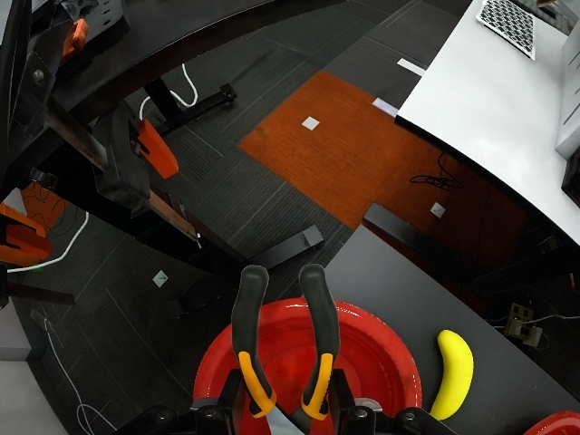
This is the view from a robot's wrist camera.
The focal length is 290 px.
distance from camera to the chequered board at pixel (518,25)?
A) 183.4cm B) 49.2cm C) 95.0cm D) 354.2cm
B
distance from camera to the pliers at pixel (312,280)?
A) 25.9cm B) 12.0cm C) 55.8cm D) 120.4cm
B
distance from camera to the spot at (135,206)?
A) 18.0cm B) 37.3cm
A
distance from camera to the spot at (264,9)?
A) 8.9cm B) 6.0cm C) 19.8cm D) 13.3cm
D
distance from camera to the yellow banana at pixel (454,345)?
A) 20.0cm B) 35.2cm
A
